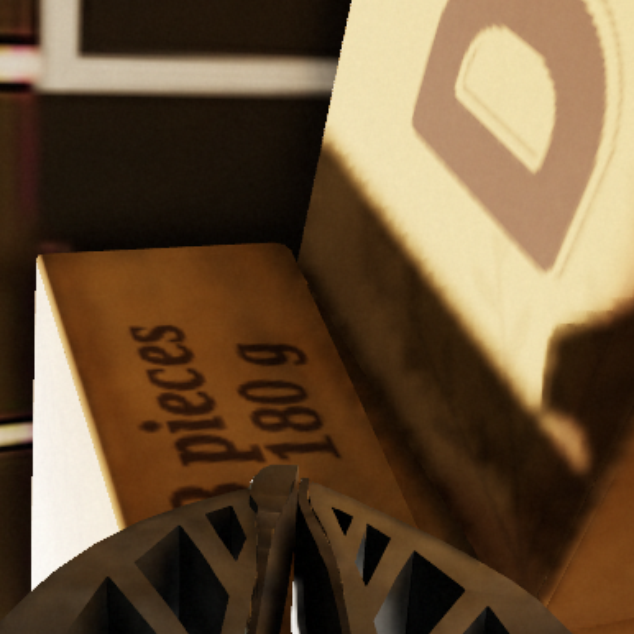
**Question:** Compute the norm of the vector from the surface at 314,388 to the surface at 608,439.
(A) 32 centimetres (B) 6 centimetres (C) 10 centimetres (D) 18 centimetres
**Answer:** B

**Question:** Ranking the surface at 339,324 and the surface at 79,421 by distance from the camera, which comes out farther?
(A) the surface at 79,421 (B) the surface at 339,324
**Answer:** B

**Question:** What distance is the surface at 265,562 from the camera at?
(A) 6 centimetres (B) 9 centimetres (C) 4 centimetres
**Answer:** B

